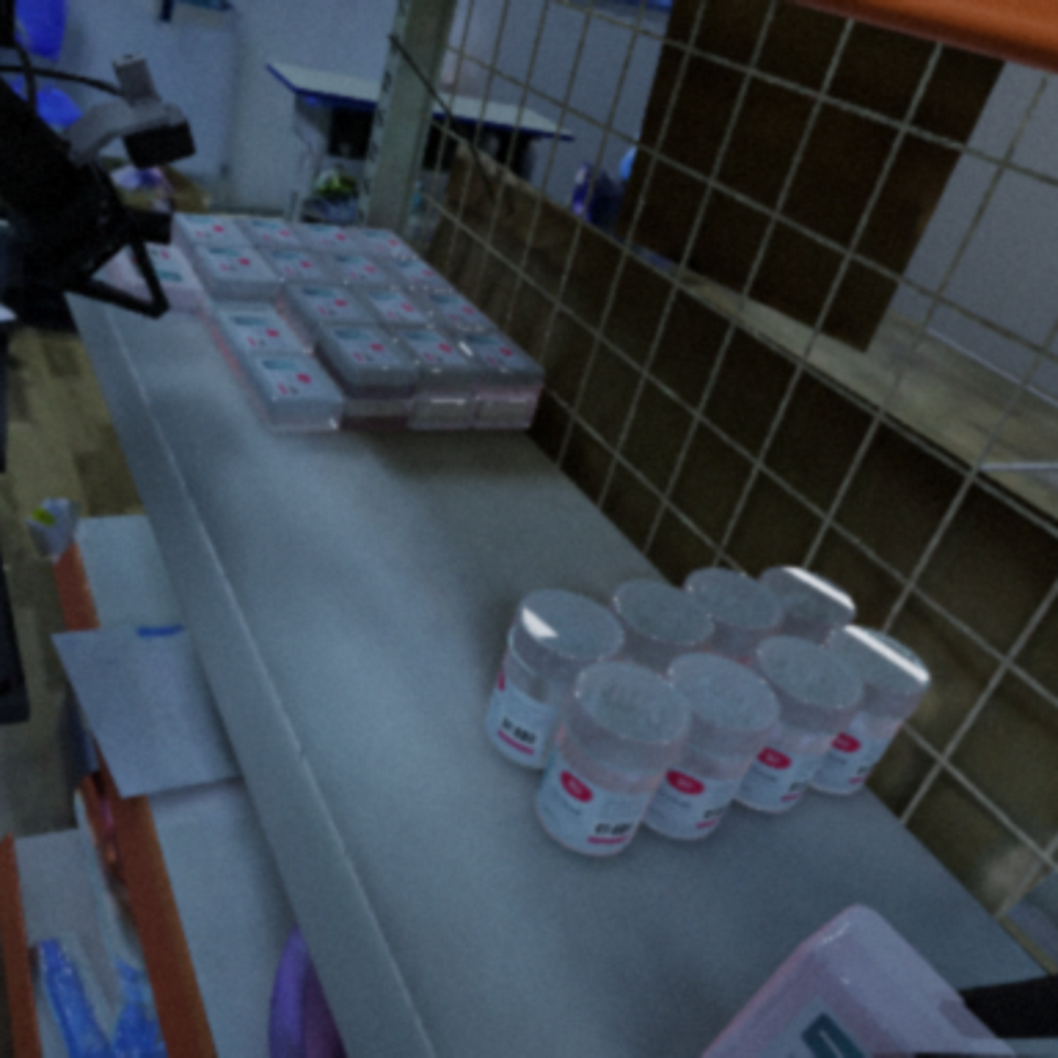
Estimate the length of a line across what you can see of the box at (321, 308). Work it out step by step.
Physical size ≈ 5.8 cm
Edges: (289, 321), (352, 296)
Apparent size = √((352 - 289)² + (321 - 296)²) = 68 px
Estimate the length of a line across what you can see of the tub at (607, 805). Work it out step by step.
Physical size ≈ 4.7 cm
Edges: (542, 773), (638, 821)
Apparent size = √((638 - 542)² + (821 - 773)²) = 107 px
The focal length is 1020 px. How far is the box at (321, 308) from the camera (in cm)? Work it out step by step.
Distance from the camera = focal length · physical size / apparent size = 1020 · 5.8 / 68 = 87.0 cm
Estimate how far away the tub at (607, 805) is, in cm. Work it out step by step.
Distance from the camera = focal length · physical size / apparent size = 1020 · 4.7 / 107 = 44.8 cm
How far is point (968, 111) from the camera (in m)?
0.518
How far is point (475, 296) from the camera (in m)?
0.918
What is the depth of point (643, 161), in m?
0.730
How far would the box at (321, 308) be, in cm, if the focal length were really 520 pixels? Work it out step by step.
Distance from the camera = focal length · physical size / apparent size = 520 · 5.8 / 68 = 44.4 cm
